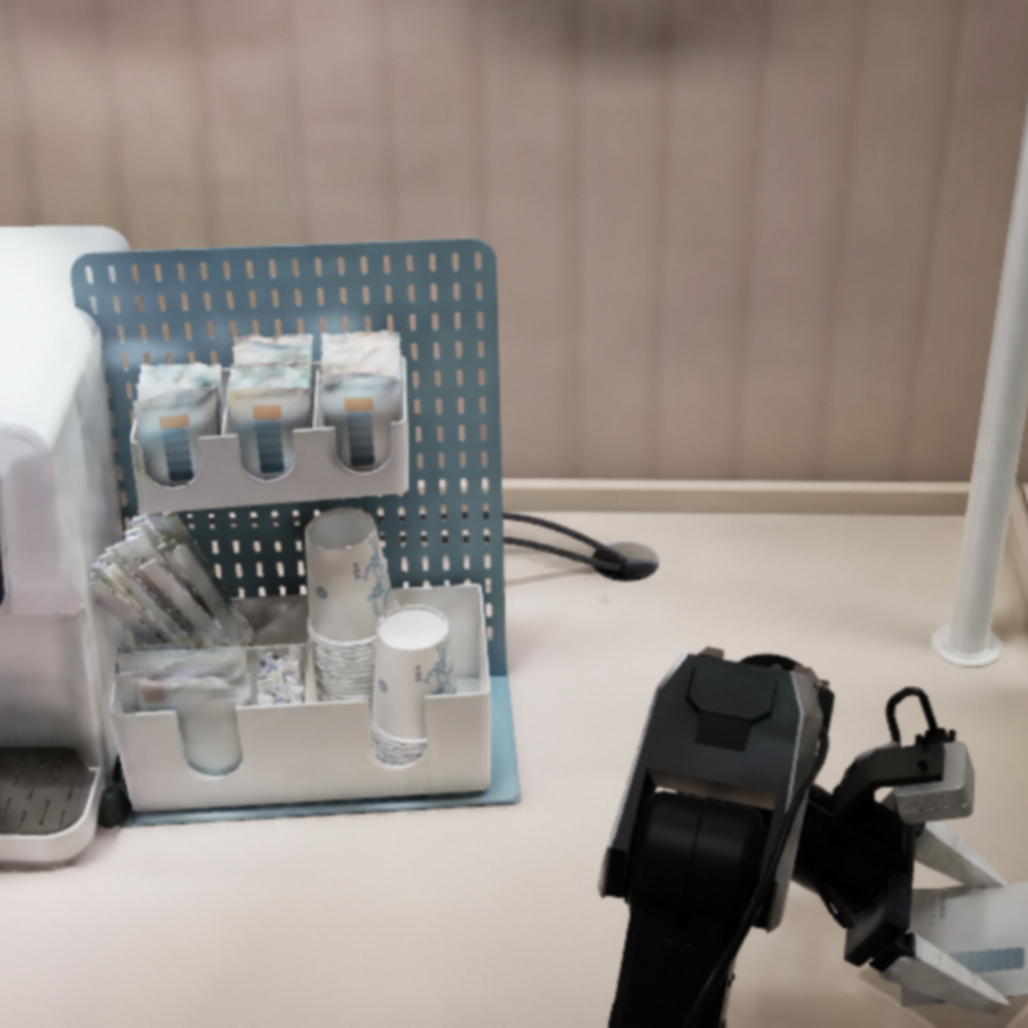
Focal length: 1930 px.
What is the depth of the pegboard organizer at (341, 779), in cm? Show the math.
Physical size ≈ 43.1 cm
Edge pixels: (281, 244), (315, 817)
Apparent size = √((315 − 281)² + (817 − 244)²) = 574 px
Distance from the camera = focal length × physical size ÷ apparent size = 1930 × 43.1 ÷ 574 = 144.9 cm
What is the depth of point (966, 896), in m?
1.20
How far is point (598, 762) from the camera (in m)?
1.50
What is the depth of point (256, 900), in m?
1.39
